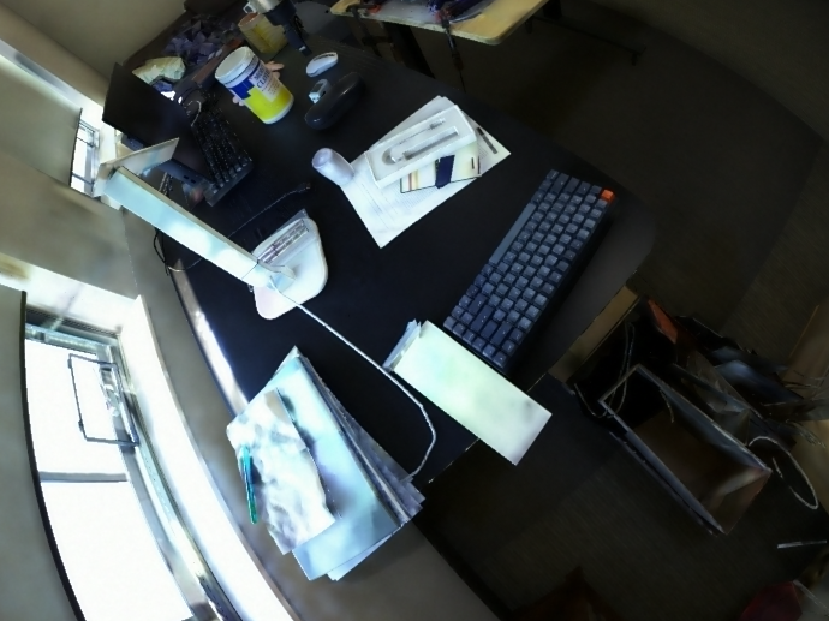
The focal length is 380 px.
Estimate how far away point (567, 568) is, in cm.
98.2
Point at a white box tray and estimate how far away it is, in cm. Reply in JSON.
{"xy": [415, 143], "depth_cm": 67.2}
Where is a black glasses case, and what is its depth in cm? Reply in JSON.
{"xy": [347, 97], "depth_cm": 77.4}
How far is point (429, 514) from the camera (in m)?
1.203
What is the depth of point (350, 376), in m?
0.621
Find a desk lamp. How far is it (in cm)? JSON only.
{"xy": [293, 282], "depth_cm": 70.2}
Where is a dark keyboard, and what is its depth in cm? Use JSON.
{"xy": [579, 221], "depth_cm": 50.0}
